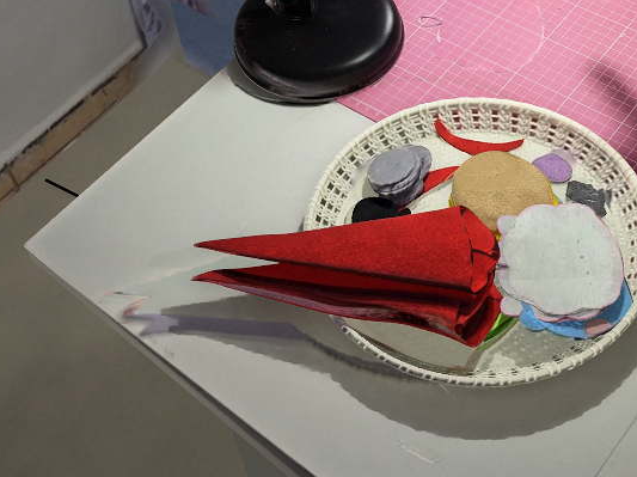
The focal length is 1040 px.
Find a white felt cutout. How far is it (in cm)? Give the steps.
Location: (583, 270)
Edge pixels: (498, 267), (622, 258)
Size in the image = sqrt((622 - 498)**2 + (267 - 258)**2) = 124 px
Real size ~ 8.7 cm
Depth = focal length * real size / size in the image = 1040 * 8.7 / 124 = 73.0 cm
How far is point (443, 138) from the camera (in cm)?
83.7
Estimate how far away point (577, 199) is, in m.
0.789
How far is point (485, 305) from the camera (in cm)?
72.2
